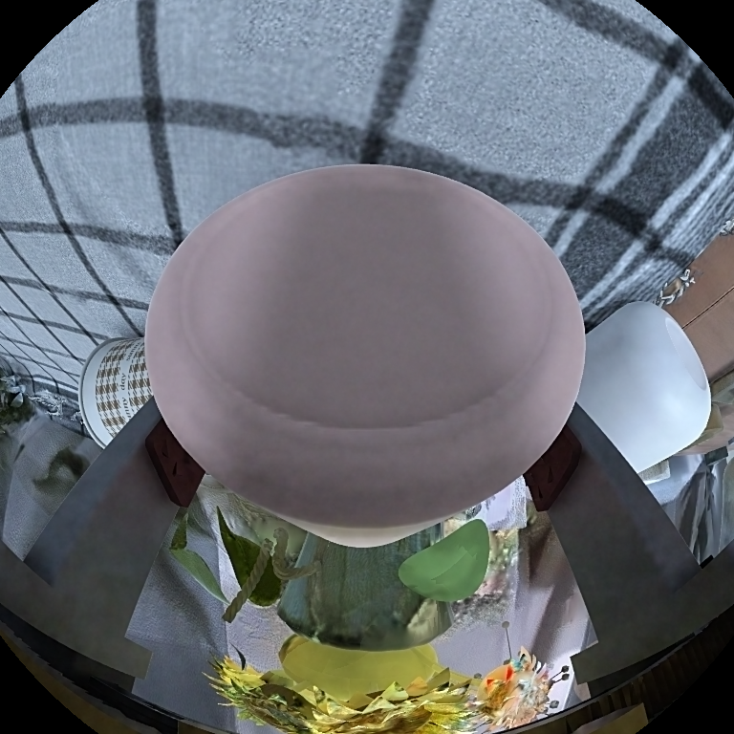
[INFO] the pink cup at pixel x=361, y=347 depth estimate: 1.2 in
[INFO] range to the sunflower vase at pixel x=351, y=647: 5.8 in
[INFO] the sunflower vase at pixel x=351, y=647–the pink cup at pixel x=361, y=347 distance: 8.7 in
